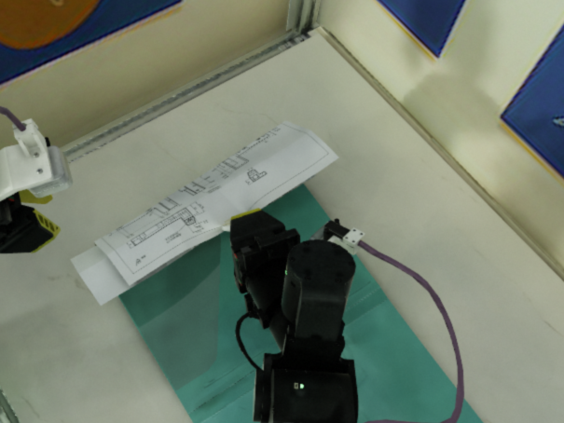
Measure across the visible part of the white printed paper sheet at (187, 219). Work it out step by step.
Real size ≈ 29.6 cm
Endpoints: (114, 266), (318, 137)
Size in pixels = √((318 - 114)² + (266 - 137)²) = 241 px
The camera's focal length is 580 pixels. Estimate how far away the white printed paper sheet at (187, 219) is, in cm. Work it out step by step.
Distance from the camera = focal length × real size / size in pixels = 580 × 29.6 / 241 = 71.2 cm
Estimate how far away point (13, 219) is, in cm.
61.8
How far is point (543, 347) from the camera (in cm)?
80.7
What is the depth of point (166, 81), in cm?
96.8
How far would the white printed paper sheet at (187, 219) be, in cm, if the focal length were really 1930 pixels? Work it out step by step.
Distance from the camera = focal length × real size / size in pixels = 1930 × 29.6 / 241 = 237.0 cm
